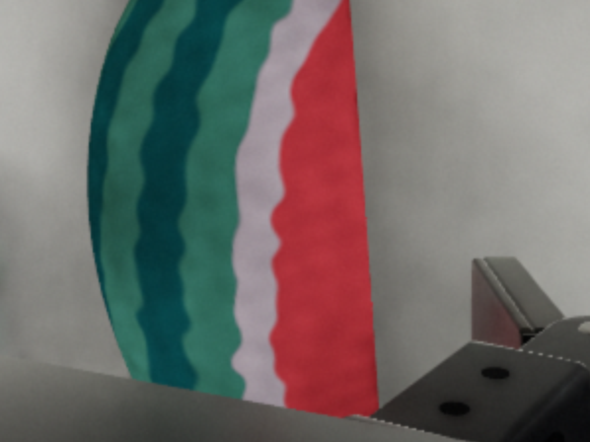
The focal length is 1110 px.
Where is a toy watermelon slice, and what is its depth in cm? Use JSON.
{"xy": [267, 225], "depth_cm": 17.9}
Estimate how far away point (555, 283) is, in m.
0.229
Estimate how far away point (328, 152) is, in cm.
17.7
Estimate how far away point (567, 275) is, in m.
0.228
